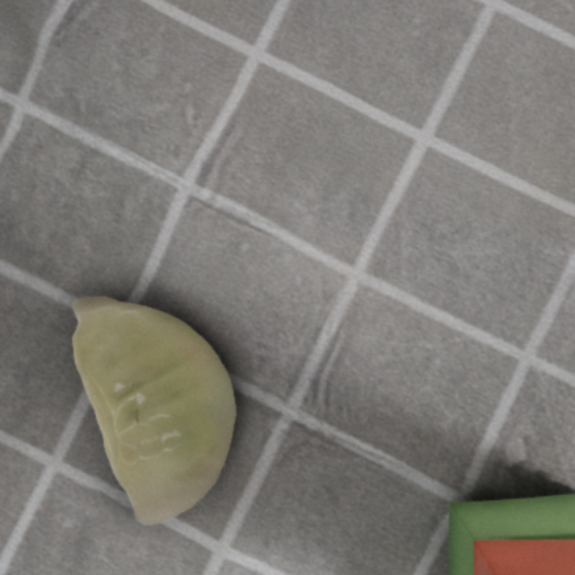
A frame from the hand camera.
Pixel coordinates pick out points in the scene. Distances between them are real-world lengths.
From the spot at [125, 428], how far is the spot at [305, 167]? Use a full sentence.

Measured point to point, the spot at [125, 428] and the spot at [305, 167] are 76 mm apart.

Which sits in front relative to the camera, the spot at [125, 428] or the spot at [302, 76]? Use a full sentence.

Of the spot at [125, 428] and the spot at [302, 76], nearest the camera position is the spot at [125, 428].

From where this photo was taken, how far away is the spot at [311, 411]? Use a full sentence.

The estimated depth of the spot at [311, 411] from the camera is 155 mm.

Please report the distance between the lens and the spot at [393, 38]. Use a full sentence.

The z-distance from the camera to the spot at [393, 38] is 161 mm.

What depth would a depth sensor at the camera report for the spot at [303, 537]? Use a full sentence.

The camera is separated from the spot at [303, 537] by 154 mm.

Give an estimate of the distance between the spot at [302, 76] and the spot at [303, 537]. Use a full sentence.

In the real scene, the spot at [302, 76] and the spot at [303, 537] are separated by 117 mm, point to point.

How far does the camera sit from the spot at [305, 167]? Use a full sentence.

The spot at [305, 167] is at a depth of 159 mm.

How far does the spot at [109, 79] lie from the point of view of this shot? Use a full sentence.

The spot at [109, 79] has a depth from the camera of 165 mm.

